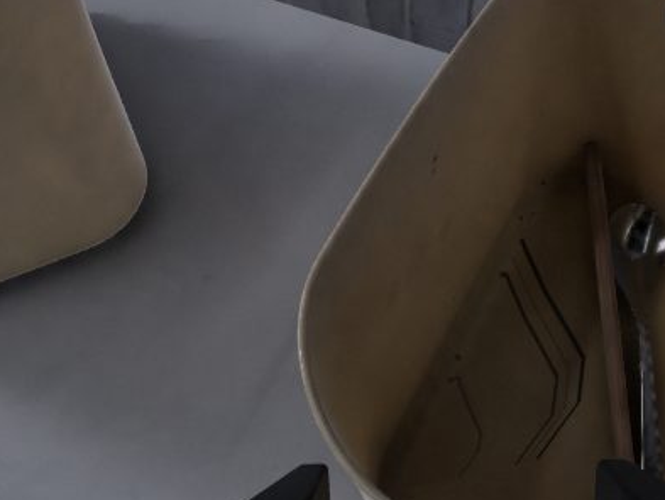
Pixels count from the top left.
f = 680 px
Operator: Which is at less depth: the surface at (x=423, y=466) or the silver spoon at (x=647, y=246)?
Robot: I'd say the surface at (x=423, y=466).
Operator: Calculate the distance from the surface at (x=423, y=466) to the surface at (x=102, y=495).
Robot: I get 13.3 centimetres.
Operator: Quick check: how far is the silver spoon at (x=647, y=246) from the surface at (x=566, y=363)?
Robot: It's about 7.8 centimetres.
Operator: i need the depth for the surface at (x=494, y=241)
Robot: I'd estimate 33.0 centimetres.
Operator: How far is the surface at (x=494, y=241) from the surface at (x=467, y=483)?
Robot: Looks like 11.9 centimetres.
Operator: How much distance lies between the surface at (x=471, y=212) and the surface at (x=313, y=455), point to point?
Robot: I get 12.3 centimetres.
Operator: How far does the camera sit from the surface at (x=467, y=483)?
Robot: Its depth is about 27.3 centimetres.
